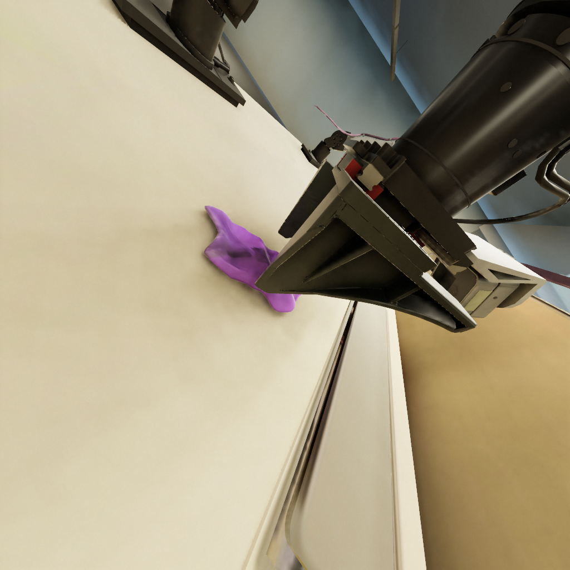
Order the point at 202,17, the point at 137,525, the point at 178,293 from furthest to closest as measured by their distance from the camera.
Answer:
the point at 202,17 → the point at 178,293 → the point at 137,525

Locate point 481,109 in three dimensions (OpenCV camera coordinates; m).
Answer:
(0.081, -0.072, 0.070)

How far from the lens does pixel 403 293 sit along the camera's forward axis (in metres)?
0.09

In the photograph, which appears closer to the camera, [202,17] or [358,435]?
[358,435]

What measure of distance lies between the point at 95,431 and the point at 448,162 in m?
0.19

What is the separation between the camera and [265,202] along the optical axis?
255mm

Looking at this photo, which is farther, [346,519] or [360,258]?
[346,519]

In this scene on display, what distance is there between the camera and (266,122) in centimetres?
49.9

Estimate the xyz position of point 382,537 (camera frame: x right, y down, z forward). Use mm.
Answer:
(73, 191, 128)

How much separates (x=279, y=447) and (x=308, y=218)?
0.460 ft

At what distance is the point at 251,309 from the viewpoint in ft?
0.47

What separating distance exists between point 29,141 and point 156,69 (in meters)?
0.23

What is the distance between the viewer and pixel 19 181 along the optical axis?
81 millimetres

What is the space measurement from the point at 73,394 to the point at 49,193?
9.9cm

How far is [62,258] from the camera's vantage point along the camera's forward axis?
0.08 metres

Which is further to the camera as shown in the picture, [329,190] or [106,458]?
[329,190]

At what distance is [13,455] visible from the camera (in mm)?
53

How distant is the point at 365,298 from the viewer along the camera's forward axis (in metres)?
0.10

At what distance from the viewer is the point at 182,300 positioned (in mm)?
108

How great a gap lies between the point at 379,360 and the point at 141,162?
1.228 ft

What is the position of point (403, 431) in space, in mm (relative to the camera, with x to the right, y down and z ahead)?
(164, 202, 234)

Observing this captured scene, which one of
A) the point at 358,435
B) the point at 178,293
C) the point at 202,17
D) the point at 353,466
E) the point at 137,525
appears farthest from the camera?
the point at 202,17

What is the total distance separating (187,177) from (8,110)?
0.09 metres
